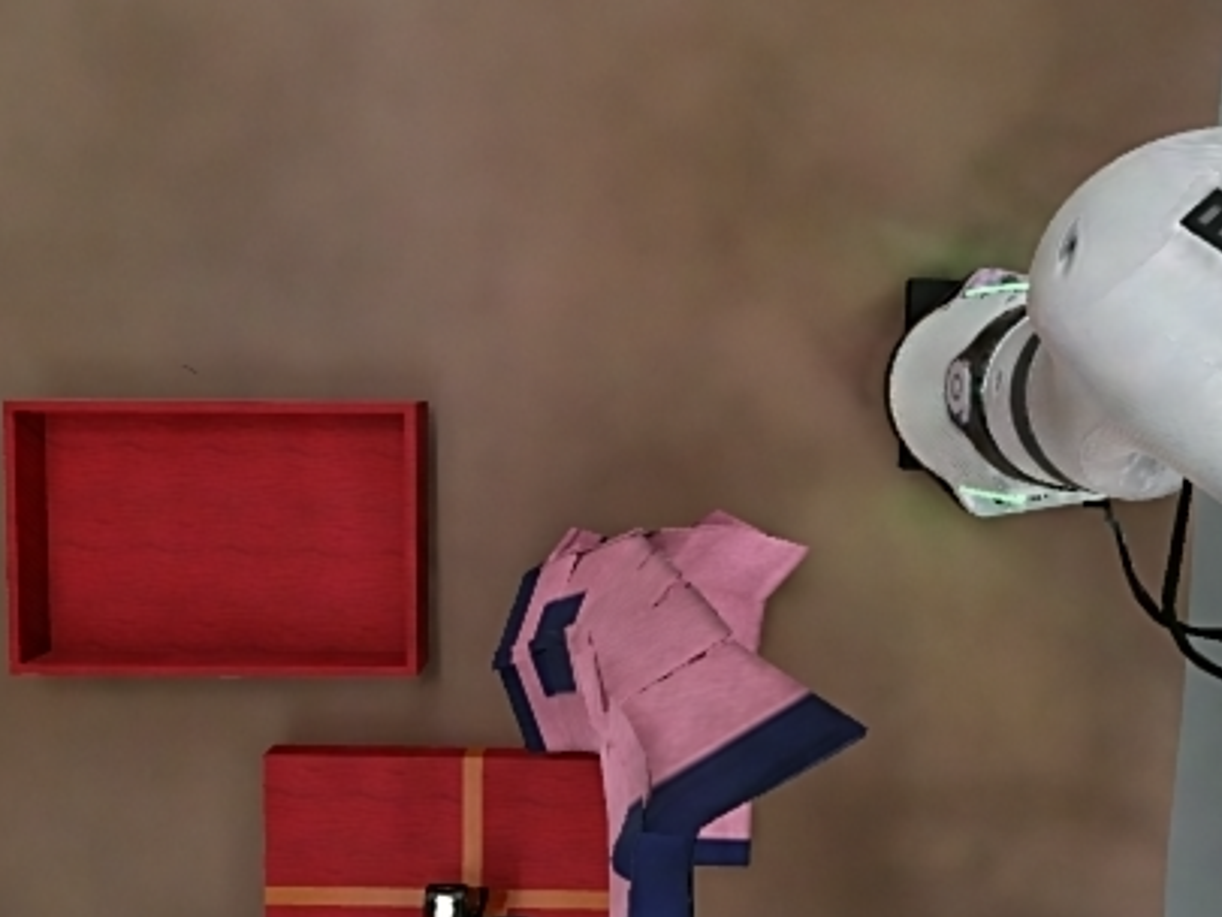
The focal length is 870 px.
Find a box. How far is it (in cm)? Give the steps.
Location: (270, 562)
Edges: (6, 538), (427, 538)
Size in the image = 427 - 6 = 421 px
True size ≈ 32.1 cm
Distance from the camera = focal length × true size / size in the image = 870 × 32.1 / 421 = 66.3 cm
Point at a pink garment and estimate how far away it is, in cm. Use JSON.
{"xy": [650, 607], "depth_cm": 35.5}
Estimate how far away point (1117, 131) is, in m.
0.69
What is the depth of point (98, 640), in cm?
69.8
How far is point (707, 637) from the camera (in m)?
0.27
